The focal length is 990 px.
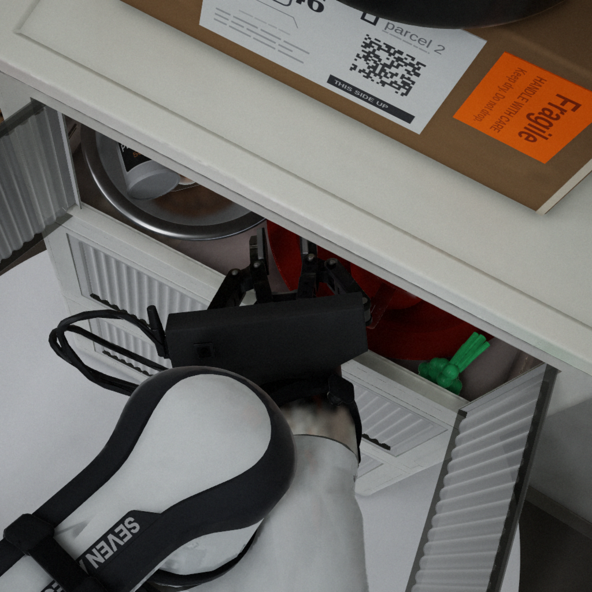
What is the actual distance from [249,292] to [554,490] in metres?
1.375

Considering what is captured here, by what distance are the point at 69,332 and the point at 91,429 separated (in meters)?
0.142

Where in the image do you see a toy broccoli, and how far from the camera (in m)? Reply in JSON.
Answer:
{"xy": [470, 349], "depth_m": 0.847}

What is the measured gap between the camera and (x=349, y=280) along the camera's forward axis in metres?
0.768

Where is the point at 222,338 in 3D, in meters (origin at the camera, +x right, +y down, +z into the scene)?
(-0.048, 0.028, 0.644)

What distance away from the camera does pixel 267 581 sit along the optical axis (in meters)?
0.589

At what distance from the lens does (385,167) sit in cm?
62.9

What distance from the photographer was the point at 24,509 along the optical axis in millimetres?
1320

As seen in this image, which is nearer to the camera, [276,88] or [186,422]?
[186,422]

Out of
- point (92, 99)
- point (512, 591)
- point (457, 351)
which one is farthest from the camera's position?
point (512, 591)

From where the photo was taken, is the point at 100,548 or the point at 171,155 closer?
the point at 100,548

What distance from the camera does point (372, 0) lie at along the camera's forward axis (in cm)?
45.9

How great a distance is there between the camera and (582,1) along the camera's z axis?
0.499 meters

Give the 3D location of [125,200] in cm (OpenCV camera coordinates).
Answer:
(-14.0, -7.8, 81.3)

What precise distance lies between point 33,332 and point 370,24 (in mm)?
969

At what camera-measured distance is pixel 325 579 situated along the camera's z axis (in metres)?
0.589

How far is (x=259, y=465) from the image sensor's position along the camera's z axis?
525 millimetres

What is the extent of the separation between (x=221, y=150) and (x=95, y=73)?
0.093 metres
